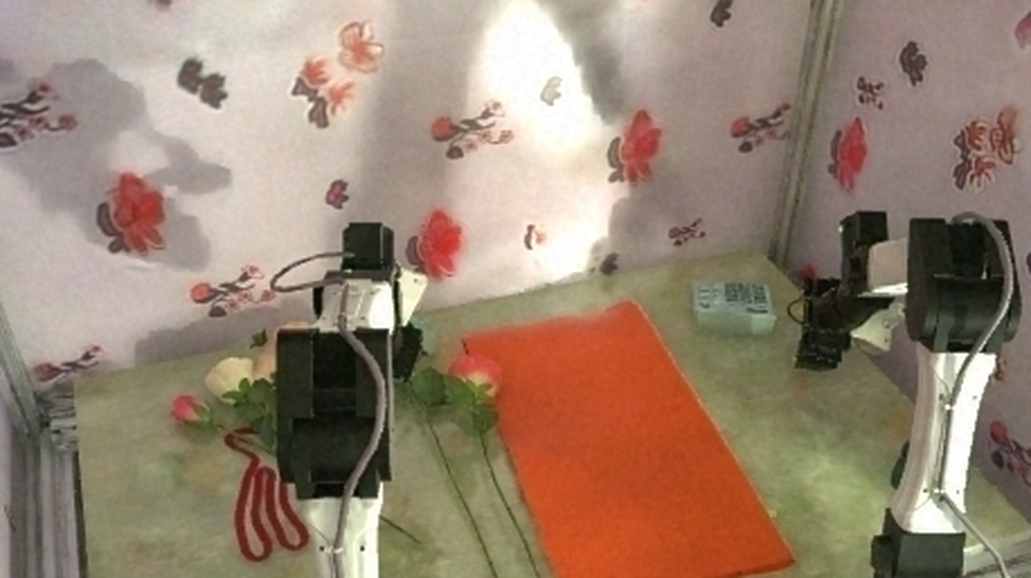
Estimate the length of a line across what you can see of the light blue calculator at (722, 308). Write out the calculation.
Real size ≈ 12.5 cm
Opposite edges: (693, 308), (772, 308)
Apparent size = 772 − 693 = 79 px
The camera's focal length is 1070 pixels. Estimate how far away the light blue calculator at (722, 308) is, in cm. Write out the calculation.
Depth = focal length × real size ÷ apparent size = 1070 × 12.5 ÷ 79 = 169.3 cm
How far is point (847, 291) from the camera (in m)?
1.298
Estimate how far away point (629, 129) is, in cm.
159.4
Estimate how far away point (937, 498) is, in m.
1.084
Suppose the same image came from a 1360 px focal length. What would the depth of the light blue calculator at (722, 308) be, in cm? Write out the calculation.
Depth = focal length × real size ÷ apparent size = 1360 × 12.5 ÷ 79 = 215.2 cm
